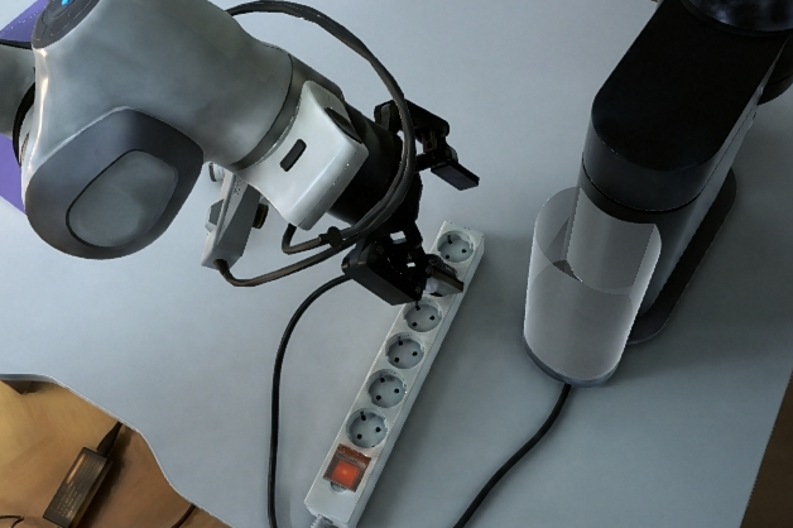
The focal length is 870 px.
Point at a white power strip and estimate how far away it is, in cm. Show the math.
Position in the image: (359, 440)
Edges: (366, 376), (415, 399)
Size in the image = sqrt((415 - 366)^2 + (399 - 376)^2) = 54 px
True size: about 5.6 cm
Distance from the camera = focal length * true size / size in the image = 870 * 5.6 / 54 = 90.2 cm
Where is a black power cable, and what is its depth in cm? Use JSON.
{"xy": [270, 497], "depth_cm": 81.1}
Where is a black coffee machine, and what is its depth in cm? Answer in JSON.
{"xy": [705, 27], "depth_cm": 71.1}
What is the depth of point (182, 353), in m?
0.916
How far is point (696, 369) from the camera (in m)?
0.859
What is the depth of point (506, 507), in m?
0.805
